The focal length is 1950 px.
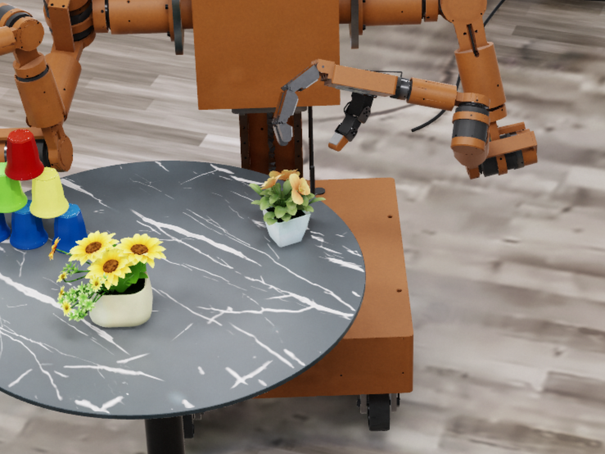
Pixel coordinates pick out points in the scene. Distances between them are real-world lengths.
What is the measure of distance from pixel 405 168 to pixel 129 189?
1.49 m

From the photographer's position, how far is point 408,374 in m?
4.19

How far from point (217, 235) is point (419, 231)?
132.2cm

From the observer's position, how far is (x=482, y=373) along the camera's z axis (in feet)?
14.89

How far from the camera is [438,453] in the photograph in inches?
169.71

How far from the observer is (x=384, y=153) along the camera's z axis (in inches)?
209.79

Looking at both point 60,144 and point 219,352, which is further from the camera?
point 60,144

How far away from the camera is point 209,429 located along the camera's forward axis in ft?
14.42

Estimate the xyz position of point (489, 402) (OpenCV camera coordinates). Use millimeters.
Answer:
(427, 402, 4450)

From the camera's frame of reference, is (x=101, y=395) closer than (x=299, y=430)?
Yes

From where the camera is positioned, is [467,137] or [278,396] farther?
[278,396]

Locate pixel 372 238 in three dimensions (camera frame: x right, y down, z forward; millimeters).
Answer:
(160, 27, 4435)

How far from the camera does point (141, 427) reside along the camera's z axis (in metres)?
4.41

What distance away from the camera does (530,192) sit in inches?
203.00

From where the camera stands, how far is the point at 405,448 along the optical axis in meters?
4.33

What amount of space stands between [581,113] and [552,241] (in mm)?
638

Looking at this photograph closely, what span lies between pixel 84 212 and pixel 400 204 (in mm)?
1441

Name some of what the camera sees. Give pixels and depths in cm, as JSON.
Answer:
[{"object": "green plastic cup", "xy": [8, 197], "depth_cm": 371.3}, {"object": "red plastic cup", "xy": [16, 157], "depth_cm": 365.5}, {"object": "yellow plastic cup", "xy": [46, 202], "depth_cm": 369.2}, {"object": "white pot", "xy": [292, 220], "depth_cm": 370.0}]
